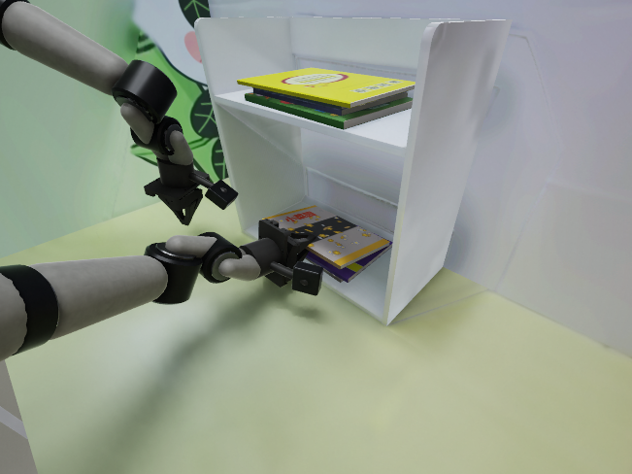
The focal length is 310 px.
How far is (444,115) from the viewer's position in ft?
1.059

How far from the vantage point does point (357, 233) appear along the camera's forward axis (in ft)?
1.987

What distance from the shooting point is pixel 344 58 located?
0.529 metres

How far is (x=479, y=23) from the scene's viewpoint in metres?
0.299

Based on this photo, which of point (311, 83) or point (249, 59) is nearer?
point (311, 83)

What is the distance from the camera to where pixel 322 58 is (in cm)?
56.1

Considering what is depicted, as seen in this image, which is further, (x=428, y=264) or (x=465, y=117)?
(x=428, y=264)

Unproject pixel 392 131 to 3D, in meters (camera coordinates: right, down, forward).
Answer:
(0.092, -0.123, 0.359)

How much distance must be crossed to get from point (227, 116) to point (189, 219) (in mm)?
212

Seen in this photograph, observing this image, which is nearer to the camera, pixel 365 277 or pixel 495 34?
pixel 495 34

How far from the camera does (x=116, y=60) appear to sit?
43.2 cm

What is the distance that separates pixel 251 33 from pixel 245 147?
188mm

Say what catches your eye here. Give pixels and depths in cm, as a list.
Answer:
- yellow edged book [334,250]: 53.5 cm
- white bookshelf [428,216]: 40.9 cm
- green picture book [291,108]: 42.3 cm

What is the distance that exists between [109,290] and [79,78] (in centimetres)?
32.5

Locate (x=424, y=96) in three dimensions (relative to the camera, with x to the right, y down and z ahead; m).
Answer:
(0.102, -0.129, 0.280)

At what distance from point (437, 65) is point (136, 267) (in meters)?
0.344

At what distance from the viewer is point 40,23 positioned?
405 mm

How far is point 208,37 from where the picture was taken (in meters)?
0.498
